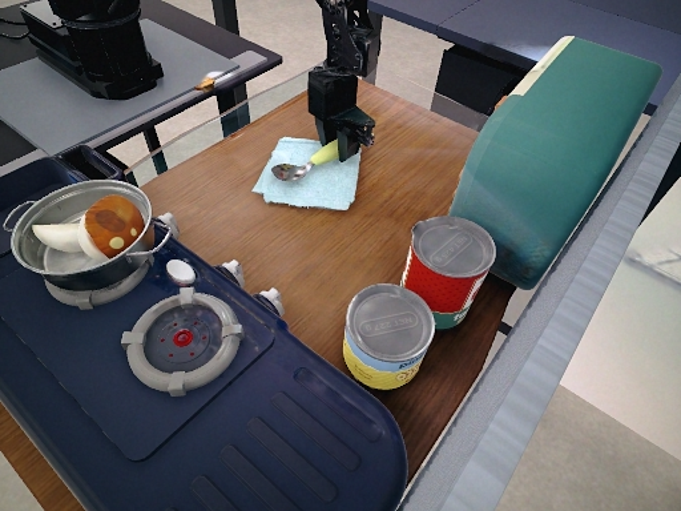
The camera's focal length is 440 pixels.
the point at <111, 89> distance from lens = 0.583 metres
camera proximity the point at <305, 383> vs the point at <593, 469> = the point at <305, 383>
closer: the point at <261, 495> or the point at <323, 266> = the point at <261, 495>
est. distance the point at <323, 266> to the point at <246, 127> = 0.254 metres
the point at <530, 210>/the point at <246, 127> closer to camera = the point at <530, 210>
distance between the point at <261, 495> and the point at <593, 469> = 0.991 metres
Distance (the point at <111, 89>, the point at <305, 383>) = 0.495 metres
